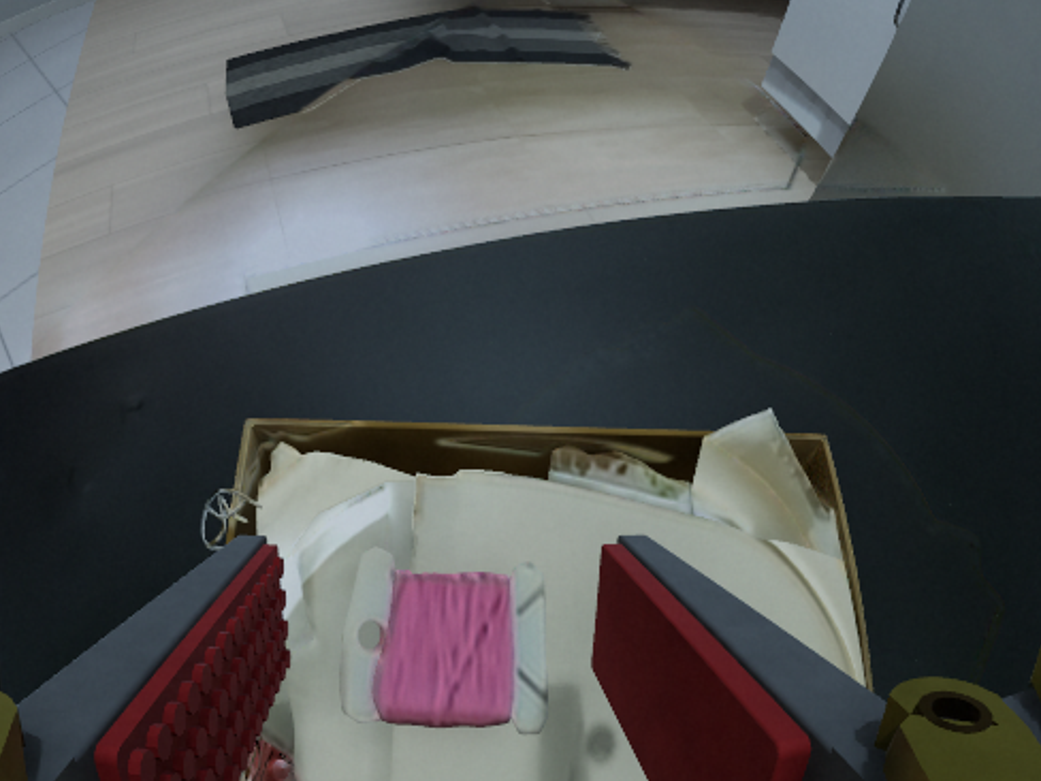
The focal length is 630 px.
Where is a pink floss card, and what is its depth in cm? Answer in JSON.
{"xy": [483, 651], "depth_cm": 12.2}
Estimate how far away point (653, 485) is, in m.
0.152
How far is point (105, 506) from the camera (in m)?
0.198
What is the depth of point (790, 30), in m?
1.181
